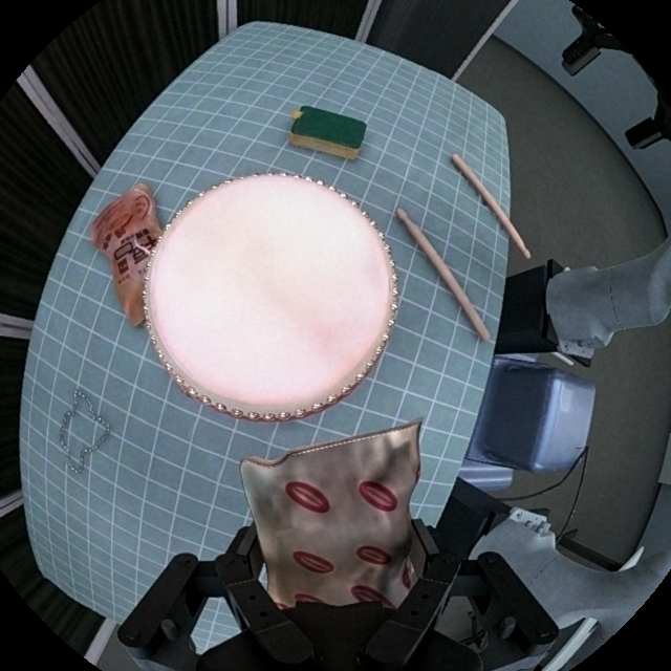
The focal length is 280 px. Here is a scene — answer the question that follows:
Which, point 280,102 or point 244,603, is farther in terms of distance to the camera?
point 280,102

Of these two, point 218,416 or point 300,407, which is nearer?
point 300,407

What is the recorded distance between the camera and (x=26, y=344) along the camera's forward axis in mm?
450

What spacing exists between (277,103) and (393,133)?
0.685 feet

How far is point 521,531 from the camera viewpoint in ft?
1.084

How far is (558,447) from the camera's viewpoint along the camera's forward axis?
0.389 m

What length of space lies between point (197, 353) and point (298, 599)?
0.173 metres

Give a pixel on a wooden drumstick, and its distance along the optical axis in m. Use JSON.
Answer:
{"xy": [515, 237], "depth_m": 0.415}

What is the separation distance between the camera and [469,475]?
2.476 ft

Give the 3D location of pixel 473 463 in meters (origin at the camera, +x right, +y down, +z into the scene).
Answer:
(0.446, 0.416, 0.773)

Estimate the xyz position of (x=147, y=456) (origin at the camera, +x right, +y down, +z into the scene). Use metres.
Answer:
(-0.245, 0.158, 0.287)

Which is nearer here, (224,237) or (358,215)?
(224,237)

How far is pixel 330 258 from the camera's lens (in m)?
0.215

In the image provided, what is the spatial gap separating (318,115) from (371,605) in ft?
1.663

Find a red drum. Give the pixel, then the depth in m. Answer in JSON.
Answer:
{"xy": [291, 309], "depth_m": 0.206}

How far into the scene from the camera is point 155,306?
0.184 m

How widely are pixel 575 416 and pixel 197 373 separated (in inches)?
24.97

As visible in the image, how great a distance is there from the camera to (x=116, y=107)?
388 mm

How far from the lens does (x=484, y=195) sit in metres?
0.409

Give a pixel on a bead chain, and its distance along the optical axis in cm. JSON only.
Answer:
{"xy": [91, 410], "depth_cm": 26.7}
